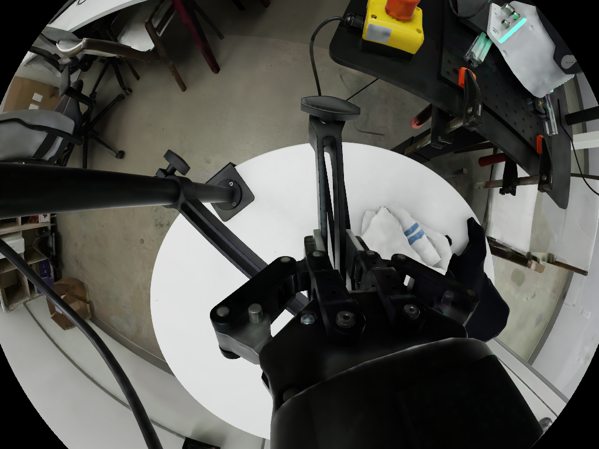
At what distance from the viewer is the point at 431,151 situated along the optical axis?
53.9cm

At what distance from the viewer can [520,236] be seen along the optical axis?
2.199 ft

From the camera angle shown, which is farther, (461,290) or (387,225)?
(387,225)

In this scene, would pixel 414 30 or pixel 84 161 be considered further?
pixel 84 161

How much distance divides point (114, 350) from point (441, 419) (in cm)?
203.1

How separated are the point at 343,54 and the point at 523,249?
115.8cm

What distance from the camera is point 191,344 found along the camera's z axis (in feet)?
1.445

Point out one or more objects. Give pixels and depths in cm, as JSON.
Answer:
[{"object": "desk chair", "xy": [69, 127], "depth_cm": 65.2}, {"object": "black stand", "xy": [51, 194], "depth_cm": 6.2}, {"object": "yellow emergency stop box", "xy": [399, 44], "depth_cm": 19.4}]

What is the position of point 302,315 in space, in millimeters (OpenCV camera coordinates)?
(1, 37, 85)

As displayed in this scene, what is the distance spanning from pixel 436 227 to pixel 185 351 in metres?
0.646

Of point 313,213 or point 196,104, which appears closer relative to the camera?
point 313,213

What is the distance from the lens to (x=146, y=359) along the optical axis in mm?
1189

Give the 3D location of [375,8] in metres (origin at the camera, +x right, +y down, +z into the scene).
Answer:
(0.093, -0.264, 0.168)

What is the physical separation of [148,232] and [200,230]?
4.122 ft

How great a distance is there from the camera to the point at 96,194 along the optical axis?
3.88 inches

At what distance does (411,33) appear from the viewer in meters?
0.171

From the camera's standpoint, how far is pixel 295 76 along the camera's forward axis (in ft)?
3.338

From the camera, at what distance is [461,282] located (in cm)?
32.5
